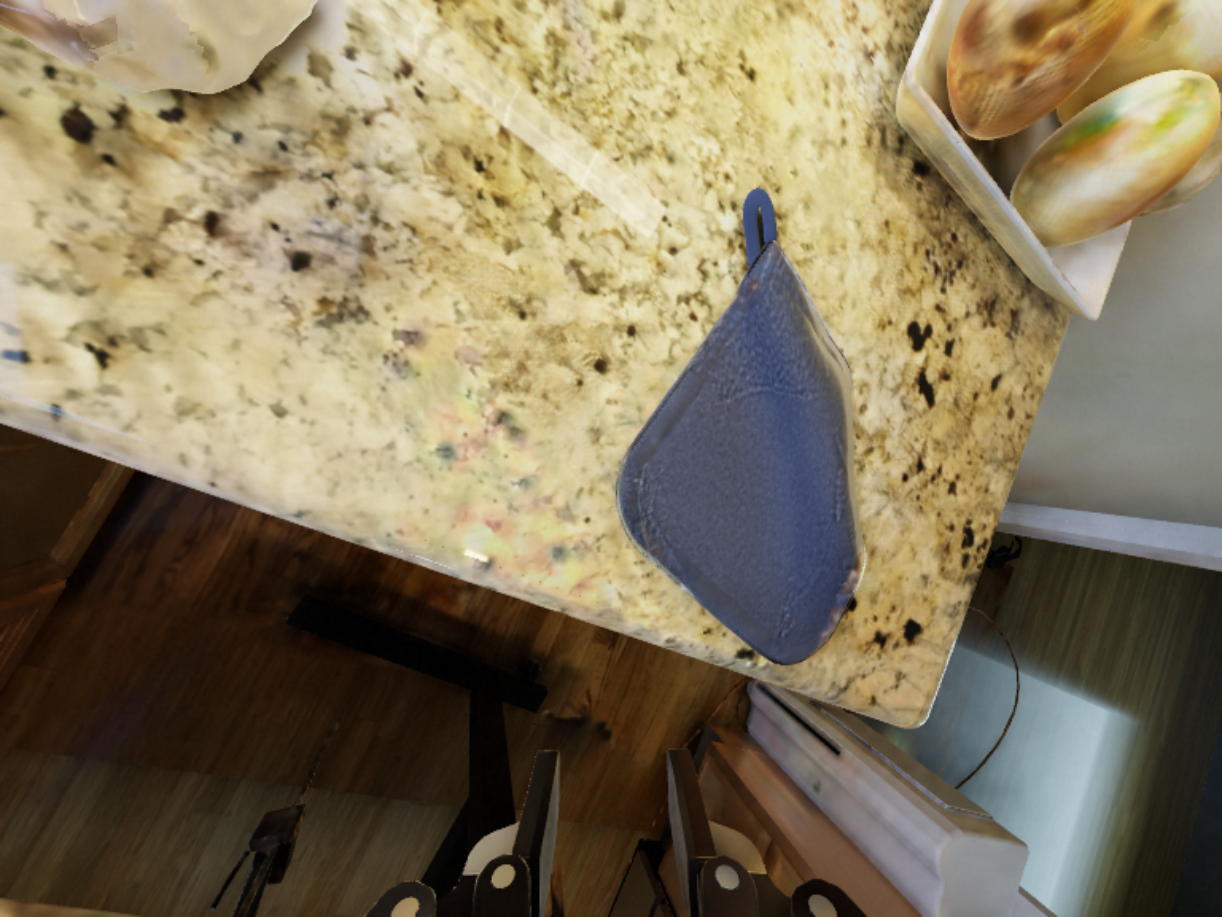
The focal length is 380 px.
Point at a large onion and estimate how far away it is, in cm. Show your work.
Location: (1138, 152)
Edge pixels: (1086, 107), (1157, 201)
Size in the image = √((1157 - 1086)² + (201 - 107)²) = 118 px
True size ≈ 7.5 cm
Distance from the camera = focal length · true size / size in the image = 380 · 7.5 / 118 = 24.2 cm
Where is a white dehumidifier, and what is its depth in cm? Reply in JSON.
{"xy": [976, 876], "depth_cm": 88.6}
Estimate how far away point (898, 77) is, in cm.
25.9
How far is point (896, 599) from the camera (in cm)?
28.9
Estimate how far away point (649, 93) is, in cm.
19.9
